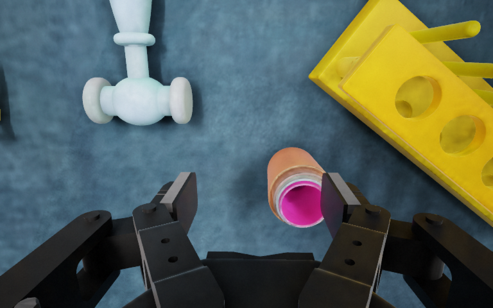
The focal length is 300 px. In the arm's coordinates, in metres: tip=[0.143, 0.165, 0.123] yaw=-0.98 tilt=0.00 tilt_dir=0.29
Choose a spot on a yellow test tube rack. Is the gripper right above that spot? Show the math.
Yellow test tube rack: at (450, 116)
Spot straight below the gripper: (258, 140)
Error right in the image ≈ 0.097 m
Error up in the image ≈ 0.036 m
Image right, in the arm's axes = (cos(yaw), sin(yaw)) = (cos(-0.98), sin(-0.98)) = (0.557, -0.830)
Image up, in the arm's axes = (-sin(yaw), cos(yaw)) = (0.830, 0.557)
Move = error right × image right + error up × image up = 0.097 × (0.557, -0.830) + 0.036 × (0.830, 0.557) = (0.084, -0.060) m
Target = tip + move = (0.143, 0.165) + (0.084, -0.060) = (0.227, 0.105) m
Distance to move = √(0.084² + (-0.060)²) = 0.103 m
Lined up (within 0.02 m)? 0.103 ≥ 0.02, so no
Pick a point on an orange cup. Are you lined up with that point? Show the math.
Orange cup: at (287, 156)
Spot straight below the gripper: (258, 140)
Error right in the image ≈ 0.022 m
Error up in the image ≈ -0.004 m
Image right, in the arm's axes = (cos(yaw), sin(yaw)) = (cos(-0.98), sin(-0.98)) = (0.557, -0.830)
Image up, in the arm's axes = (-sin(yaw), cos(yaw)) = (0.830, 0.557)
Move = error right × image right + error up × image up = 0.022 × (0.557, -0.830) + (-0.004) × (0.830, 0.557) = (0.009, -0.020) m
Target = tip + move = (0.143, 0.165) + (0.009, -0.020) = (0.152, 0.145) m
Distance to move = √(0.009² + (-0.020)²) = 0.022 m
Lined up (within 0.02 m)? 0.022 ≥ 0.02, so no
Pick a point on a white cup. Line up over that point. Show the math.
White cup: at (305, 178)
Spot straight below the gripper: (258, 140)
Error right in the image ≈ 0.030 m
Error up in the image ≈ -0.008 m
Image right, in the arm's axes = (cos(yaw), sin(yaw)) = (cos(-0.98), sin(-0.98)) = (0.557, -0.830)
Image up, in the arm's axes = (-sin(yaw), cos(yaw)) = (0.830, 0.557)
Move = error right × image right + error up × image up = 0.030 × (0.557, -0.830) + (-0.008) × (0.830, 0.557) = (0.010, -0.029) m
Target = tip + move = (0.143, 0.165) + (0.010, -0.029) = (0.153, 0.136) m
Distance to move = √(0.010² + (-0.029)²) = 0.031 m
Lined up already (within 0.02 m)? 0.031 ≥ 0.02, so no
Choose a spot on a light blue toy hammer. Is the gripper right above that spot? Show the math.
Light blue toy hammer: at (151, 104)
Spot straight below the gripper: (258, 140)
Error right in the image ≈ -0.075 m
Error up in the image ≈ 0.035 m
Image right, in the arm's axes = (cos(yaw), sin(yaw)) = (cos(-0.98), sin(-0.98)) = (0.557, -0.830)
Image up, in the arm's axes = (-sin(yaw), cos(yaw)) = (0.830, 0.557)
Move = error right × image right + error up × image up = -0.075 × (0.557, -0.830) + 0.035 × (0.830, 0.557) = (-0.013, 0.082) m
Target = tip + move = (0.143, 0.165) + (-0.013, 0.082) = (0.130, 0.247) m
Distance to move = √((-0.013)² + 0.082²) = 0.083 m
Lined up (within 0.02 m)? 0.083 ≥ 0.02, so no
